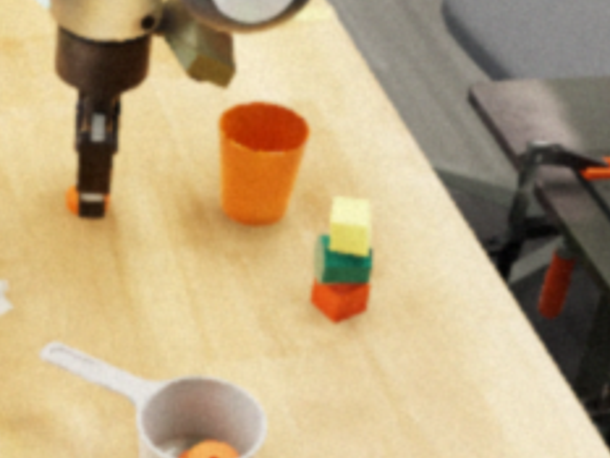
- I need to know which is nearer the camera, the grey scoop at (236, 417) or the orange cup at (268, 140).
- The grey scoop
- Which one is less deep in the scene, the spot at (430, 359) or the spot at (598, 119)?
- The spot at (430, 359)
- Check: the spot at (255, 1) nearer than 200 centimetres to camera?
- Yes
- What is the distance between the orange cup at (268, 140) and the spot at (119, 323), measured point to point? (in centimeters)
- 23.0 centimetres
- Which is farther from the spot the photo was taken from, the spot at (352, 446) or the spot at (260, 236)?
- The spot at (260, 236)
